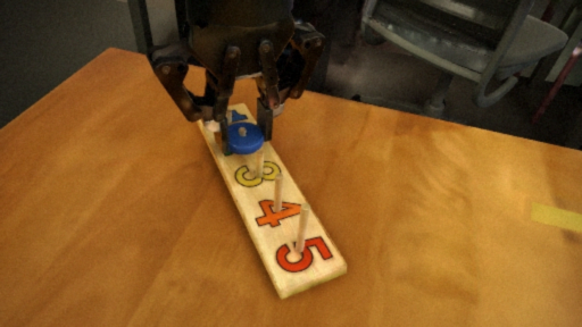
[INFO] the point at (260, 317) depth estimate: 10.6 in
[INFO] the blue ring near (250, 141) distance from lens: 14.0 in
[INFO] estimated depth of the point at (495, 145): 16.7 in
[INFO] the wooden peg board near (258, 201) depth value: 12.9 in
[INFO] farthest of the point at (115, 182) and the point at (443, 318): the point at (115, 182)
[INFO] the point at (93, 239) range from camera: 12.0 in
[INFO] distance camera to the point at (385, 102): 64.2 in
